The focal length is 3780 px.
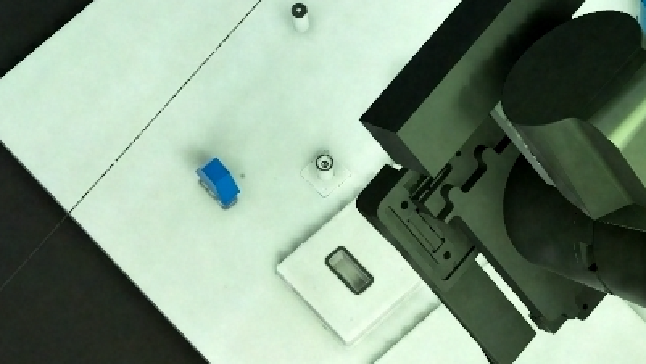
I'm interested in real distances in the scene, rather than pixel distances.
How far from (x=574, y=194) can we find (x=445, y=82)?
0.214 feet

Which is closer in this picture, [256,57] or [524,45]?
[524,45]

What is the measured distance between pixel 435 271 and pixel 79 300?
36.5 centimetres

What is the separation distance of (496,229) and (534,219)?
0.022 meters

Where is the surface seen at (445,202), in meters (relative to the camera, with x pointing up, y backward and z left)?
(-0.008, -1.416, -0.046)

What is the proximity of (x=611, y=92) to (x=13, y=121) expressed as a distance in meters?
0.547

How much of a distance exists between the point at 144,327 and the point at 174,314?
17 mm

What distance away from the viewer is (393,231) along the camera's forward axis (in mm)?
1420

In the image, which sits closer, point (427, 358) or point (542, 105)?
point (542, 105)

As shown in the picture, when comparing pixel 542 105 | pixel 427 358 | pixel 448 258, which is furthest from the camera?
pixel 427 358

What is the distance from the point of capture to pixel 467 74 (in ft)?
4.472

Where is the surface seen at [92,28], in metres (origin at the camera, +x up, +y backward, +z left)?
(0.073, -1.804, 0.110)

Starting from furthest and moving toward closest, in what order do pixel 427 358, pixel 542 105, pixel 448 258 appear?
pixel 427 358 → pixel 448 258 → pixel 542 105

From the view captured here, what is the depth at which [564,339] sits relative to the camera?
1.735 m

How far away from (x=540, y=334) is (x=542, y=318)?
0.284m

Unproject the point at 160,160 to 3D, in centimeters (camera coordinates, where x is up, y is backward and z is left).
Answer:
(1.0, -178.1, 7.7)

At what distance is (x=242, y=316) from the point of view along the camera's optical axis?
1.754 meters

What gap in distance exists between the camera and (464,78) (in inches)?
53.65

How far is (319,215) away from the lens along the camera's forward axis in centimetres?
176.9

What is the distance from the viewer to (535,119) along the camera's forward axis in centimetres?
131.4

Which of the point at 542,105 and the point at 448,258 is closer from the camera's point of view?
the point at 542,105

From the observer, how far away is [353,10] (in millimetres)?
1802

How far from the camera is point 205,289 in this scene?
5.770 ft
